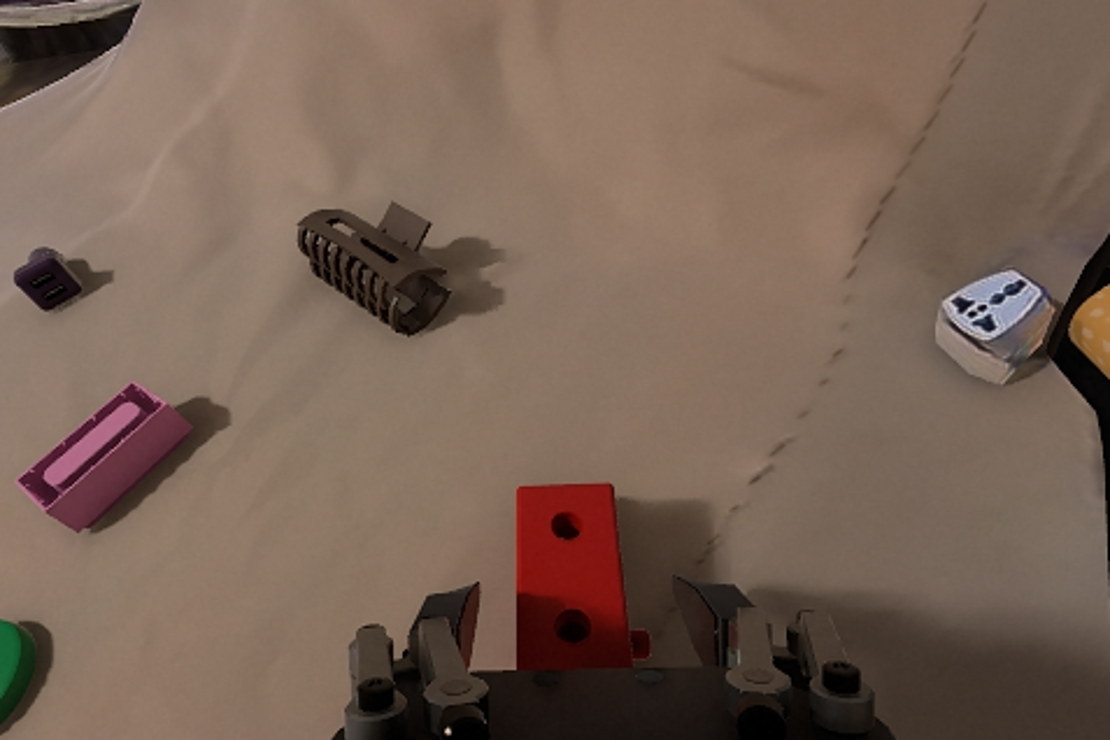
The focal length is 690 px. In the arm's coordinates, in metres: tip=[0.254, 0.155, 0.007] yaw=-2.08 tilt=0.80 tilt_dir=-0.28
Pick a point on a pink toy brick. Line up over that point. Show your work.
Pink toy brick: pixel (80, 471)
Where the gripper would land: (590, 617)
Gap right in the image ~ -0.212 m
Gap up in the image ~ 0.075 m
Image right, in the arm's axes = (cos(yaw), sin(yaw)) = (cos(-2.08), sin(-2.08)) = (-0.487, -0.873)
Image up, in the arm's axes = (-sin(yaw), cos(yaw)) = (0.873, -0.487)
Move = gap right * image right + gap up * image up = -0.212 * (-0.487, -0.873) + 0.075 * (0.873, -0.487) = (0.169, 0.149) m
New position = tip + move = (0.254, 0.155) + (0.169, 0.149) = (0.423, 0.304) m
Length of the move = sqrt(0.169**2 + 0.149**2) = 0.225 m
Lined up already (within 0.02 m)? 0.225 >= 0.02, so no
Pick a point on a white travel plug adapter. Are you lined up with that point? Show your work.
White travel plug adapter: pixel (999, 306)
Where the gripper would land: (590, 617)
Gap right in the image ~ 0.200 m
Gap up in the image ~ 0.136 m
Image right, in the arm's axes = (cos(yaw), sin(yaw)) = (cos(-2.08), sin(-2.08)) = (-0.487, -0.873)
Image up, in the arm's axes = (-sin(yaw), cos(yaw)) = (0.873, -0.487)
Move = gap right * image right + gap up * image up = 0.200 * (-0.487, -0.873) + 0.136 * (0.873, -0.487) = (0.021, -0.241) m
New position = tip + move = (0.254, 0.155) + (0.021, -0.241) = (0.275, -0.086) m
Length of the move = sqrt(0.021**2 + (-0.241)**2) = 0.242 m
Lined up (within 0.02 m)? 0.242 >= 0.02, so no
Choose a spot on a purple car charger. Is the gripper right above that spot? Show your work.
Purple car charger: pixel (50, 282)
Where the gripper would land: (590, 617)
Gap right in the image ~ -0.309 m
Gap up in the image ~ 0.232 m
Image right, in the arm's axes = (cos(yaw), sin(yaw)) = (cos(-2.08), sin(-2.08)) = (-0.487, -0.873)
Image up, in the arm's axes = (-sin(yaw), cos(yaw)) = (0.873, -0.487)
Move = gap right * image right + gap up * image up = -0.309 * (-0.487, -0.873) + 0.232 * (0.873, -0.487) = (0.353, 0.157) m
New position = tip + move = (0.254, 0.155) + (0.353, 0.157) = (0.607, 0.312) m
Length of the move = sqrt(0.353**2 + 0.157**2) = 0.386 m
Lined up (within 0.02 m)? 0.386 >= 0.02, so no
